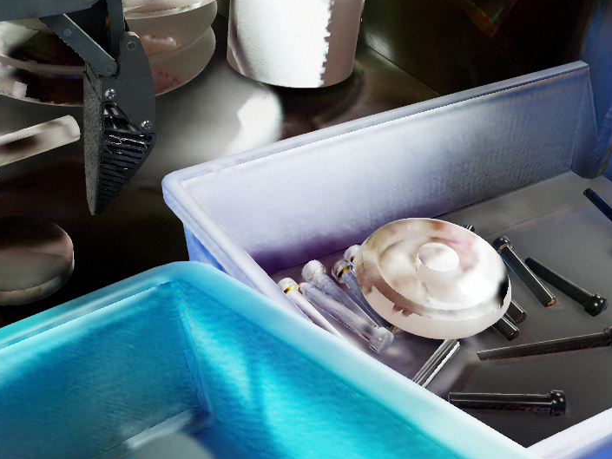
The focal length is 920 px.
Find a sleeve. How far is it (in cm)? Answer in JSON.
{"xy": [313, 37], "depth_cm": 58.1}
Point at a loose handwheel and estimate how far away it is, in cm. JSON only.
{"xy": [450, 291], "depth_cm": 42.0}
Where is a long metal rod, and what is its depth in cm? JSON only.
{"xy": [53, 137], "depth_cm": 52.4}
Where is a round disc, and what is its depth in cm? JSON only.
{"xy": [38, 271], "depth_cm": 43.0}
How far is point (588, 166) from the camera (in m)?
0.541
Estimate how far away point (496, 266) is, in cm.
43.1
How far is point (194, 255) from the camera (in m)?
0.415
